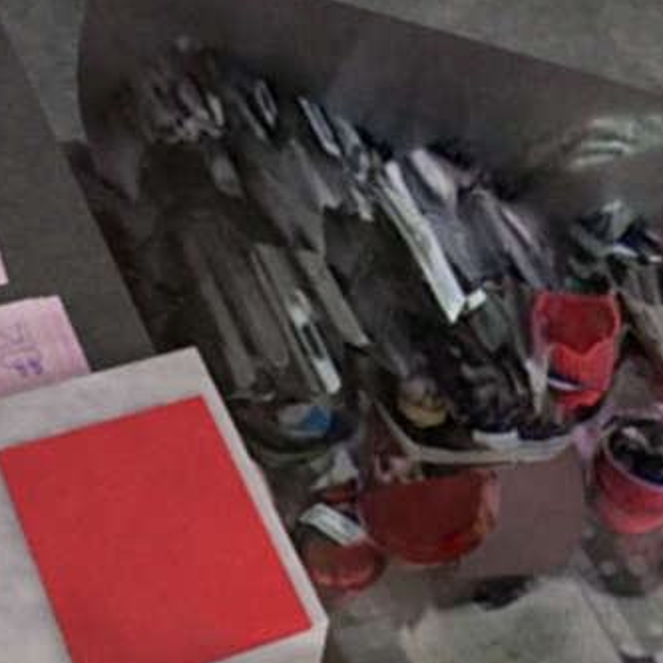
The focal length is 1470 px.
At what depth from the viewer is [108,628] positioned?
1.506 m

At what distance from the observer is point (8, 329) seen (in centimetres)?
196.2

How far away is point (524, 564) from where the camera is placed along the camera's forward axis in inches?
115.64

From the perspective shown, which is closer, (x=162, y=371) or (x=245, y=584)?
(x=245, y=584)

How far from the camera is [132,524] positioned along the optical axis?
1.592 meters

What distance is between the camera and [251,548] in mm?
1587

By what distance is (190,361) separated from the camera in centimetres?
176.3

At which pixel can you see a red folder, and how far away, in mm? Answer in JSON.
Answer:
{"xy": [200, 574], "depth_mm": 1560}

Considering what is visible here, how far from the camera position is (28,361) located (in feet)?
6.334

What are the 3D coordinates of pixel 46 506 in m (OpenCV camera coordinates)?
(-0.312, 0.192, 1.596)

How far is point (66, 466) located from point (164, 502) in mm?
119

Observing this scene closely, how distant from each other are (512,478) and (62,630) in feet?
5.012

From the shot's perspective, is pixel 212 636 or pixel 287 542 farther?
pixel 287 542

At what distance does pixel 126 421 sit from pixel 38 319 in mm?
357

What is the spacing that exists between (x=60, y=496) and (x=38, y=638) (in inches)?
6.77

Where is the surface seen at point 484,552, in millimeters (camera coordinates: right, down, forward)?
(303, 437, 2875)

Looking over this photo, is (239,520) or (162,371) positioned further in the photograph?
(162,371)

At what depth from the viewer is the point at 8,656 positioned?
1.485m
